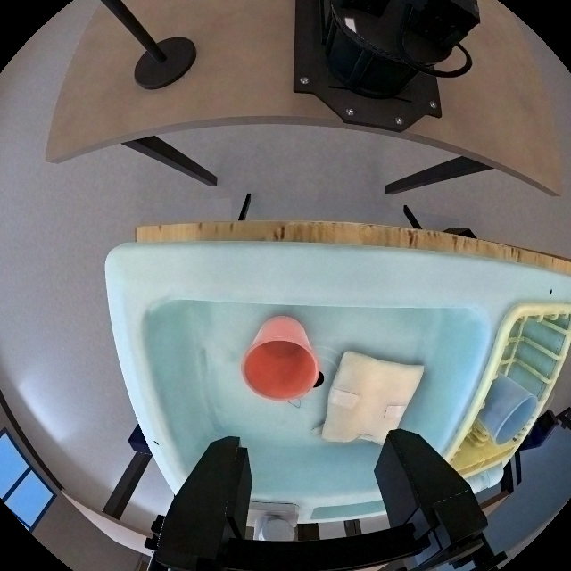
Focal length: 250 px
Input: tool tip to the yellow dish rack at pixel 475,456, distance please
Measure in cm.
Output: Estimated at 21.1 centimetres.
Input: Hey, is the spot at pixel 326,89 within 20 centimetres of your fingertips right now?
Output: Nope
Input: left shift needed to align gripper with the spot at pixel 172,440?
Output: Yep
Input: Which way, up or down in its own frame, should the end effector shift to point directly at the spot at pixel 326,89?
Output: To aim directly at the spot at pixel 326,89, the end effector must shift, in its own frame, up.
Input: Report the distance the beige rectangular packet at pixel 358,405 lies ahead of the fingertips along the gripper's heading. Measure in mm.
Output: Roughly 83 millimetres ahead of the tips.
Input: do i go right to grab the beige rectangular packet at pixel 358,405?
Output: Yep
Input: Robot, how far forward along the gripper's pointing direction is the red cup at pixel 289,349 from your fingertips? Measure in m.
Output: It's 0.100 metres.
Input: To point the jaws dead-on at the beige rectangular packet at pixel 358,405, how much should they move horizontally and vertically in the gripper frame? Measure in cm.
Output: You'd move 4.4 centimetres to the right and 4.5 centimetres down.
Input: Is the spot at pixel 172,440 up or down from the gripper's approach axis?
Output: To aim directly at the spot at pixel 172,440, the end effector must shift, in its own frame, down.
